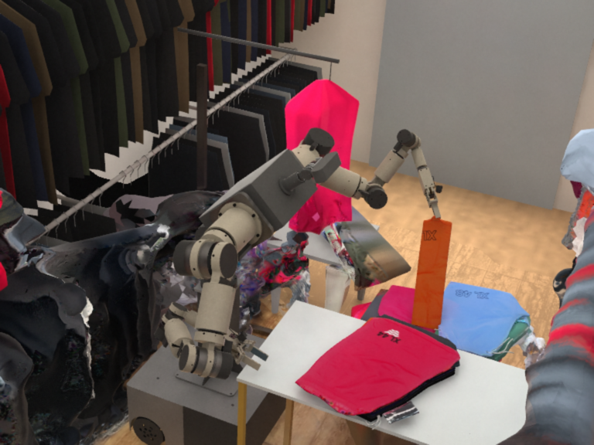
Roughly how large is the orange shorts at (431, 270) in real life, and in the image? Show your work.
Real span ≈ 42.2 cm
Endpoints: (425, 327), (437, 217)
Span in the image = √((437 - 425)² + (327 - 217)²) = 111 px
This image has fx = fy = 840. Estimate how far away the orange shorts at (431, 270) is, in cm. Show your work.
Distance from the camera = focal length × real span / span in the image = 840 × 42.2 / 111 = 319.4 cm
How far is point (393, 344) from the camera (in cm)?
270.5
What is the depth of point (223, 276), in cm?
243.8
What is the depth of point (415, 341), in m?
2.726
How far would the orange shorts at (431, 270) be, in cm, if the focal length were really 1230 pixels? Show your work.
Distance from the camera = focal length × real span / span in the image = 1230 × 42.2 / 111 = 467.6 cm
